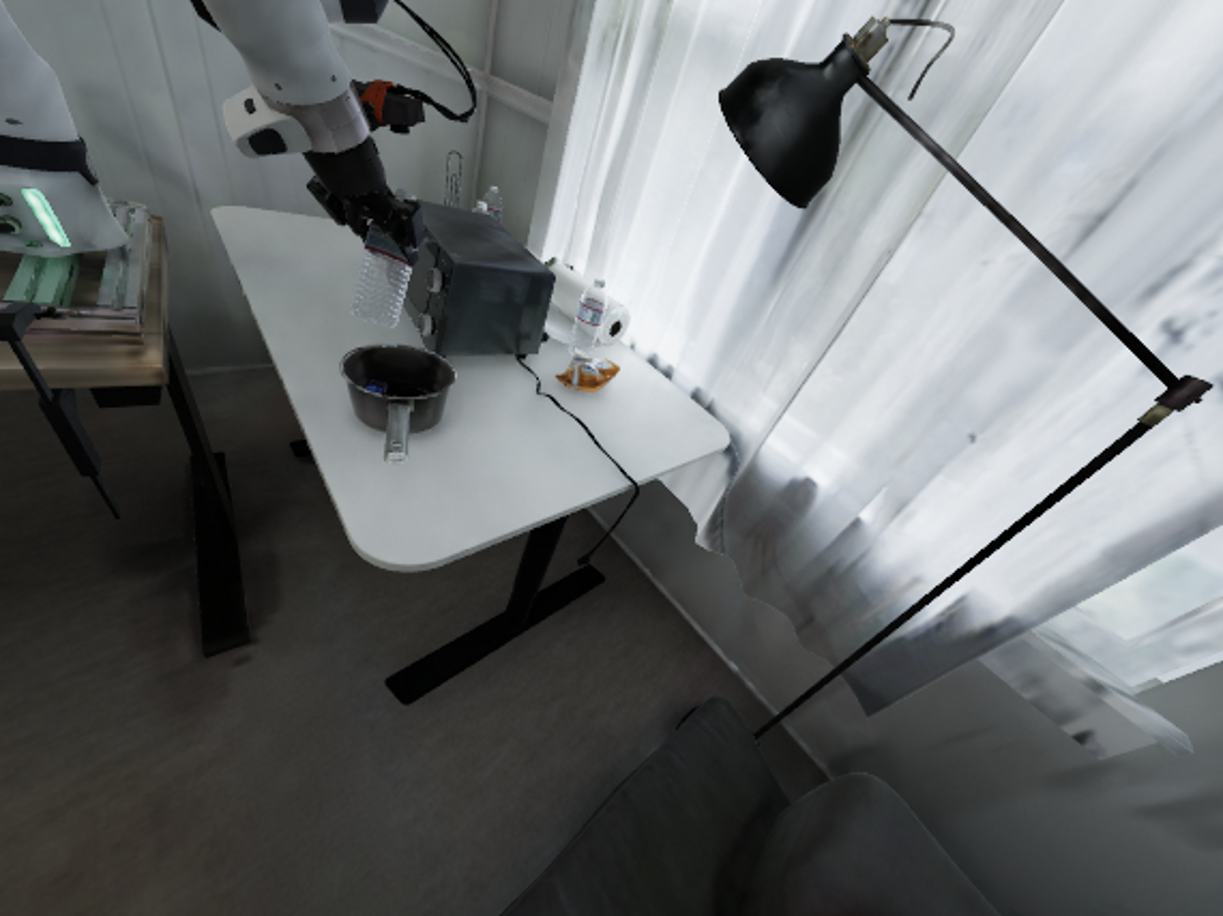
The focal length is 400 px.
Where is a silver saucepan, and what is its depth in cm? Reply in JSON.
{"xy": [393, 363], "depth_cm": 68.2}
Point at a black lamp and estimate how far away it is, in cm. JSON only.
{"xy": [801, 151], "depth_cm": 52.2}
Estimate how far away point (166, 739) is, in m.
0.807
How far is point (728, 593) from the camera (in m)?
1.285
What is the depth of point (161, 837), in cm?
71.8
